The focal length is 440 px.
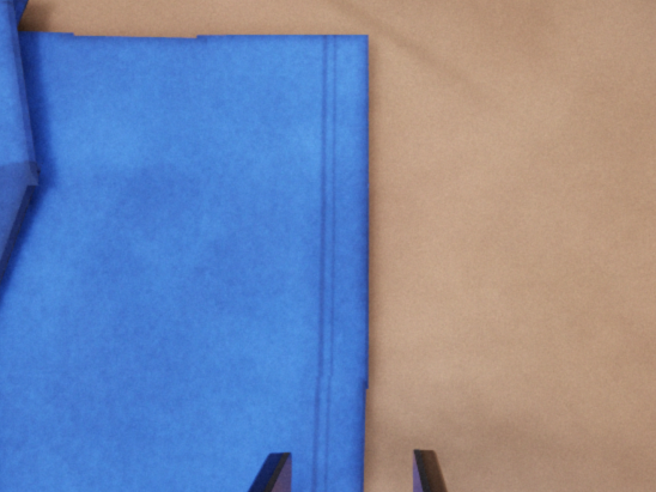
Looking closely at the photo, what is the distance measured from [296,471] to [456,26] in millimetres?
201

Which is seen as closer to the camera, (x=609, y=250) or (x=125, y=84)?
(x=609, y=250)

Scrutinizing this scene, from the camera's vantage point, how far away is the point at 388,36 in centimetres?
19.5

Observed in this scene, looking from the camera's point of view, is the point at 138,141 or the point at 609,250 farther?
the point at 138,141

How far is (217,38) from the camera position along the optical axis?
19.8cm

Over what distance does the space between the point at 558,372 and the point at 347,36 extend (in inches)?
6.68

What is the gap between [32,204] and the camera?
200 mm

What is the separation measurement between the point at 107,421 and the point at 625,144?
0.803 ft

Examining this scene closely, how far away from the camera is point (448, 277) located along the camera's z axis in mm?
183

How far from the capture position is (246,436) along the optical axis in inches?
7.14

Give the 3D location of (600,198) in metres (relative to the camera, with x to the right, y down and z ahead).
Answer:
(0.118, -0.021, 0.178)

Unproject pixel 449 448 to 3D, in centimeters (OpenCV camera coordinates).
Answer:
(5.0, 8.1, 17.7)

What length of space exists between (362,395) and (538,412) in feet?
0.236

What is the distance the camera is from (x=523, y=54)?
18.8 cm

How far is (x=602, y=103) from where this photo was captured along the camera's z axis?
0.182 metres

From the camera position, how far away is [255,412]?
182mm

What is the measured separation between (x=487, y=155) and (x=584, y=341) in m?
0.088

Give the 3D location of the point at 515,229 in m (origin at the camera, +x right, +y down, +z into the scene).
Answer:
(0.081, -0.007, 0.181)

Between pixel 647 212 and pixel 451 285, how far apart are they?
0.090 m

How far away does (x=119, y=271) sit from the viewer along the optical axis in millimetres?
193
